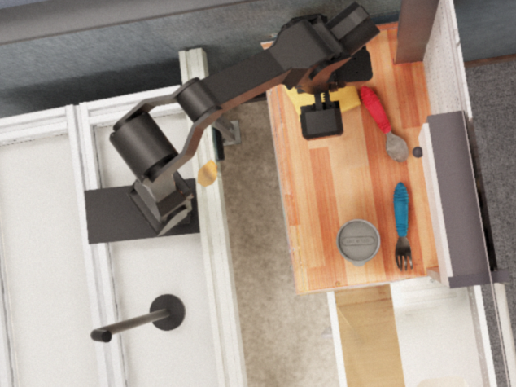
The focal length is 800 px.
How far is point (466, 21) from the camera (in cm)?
144.0
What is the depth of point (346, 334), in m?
1.341
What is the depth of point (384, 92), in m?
1.298
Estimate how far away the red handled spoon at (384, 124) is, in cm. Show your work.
Physical size ≈ 13.6 cm
Edges: (365, 85), (403, 161)
Apparent size = √((403 - 365)² + (161 - 85)²) = 85 px
Depth = focal length · physical size / apparent size = 800 · 13.6 / 85 = 128.0 cm
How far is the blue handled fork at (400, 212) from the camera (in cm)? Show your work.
Physical size ≈ 11.5 cm
Edges: (399, 182), (403, 255)
Apparent size = √((403 - 399)² + (255 - 182)²) = 73 px
Depth = focal length · physical size / apparent size = 800 · 11.5 / 73 = 126.0 cm
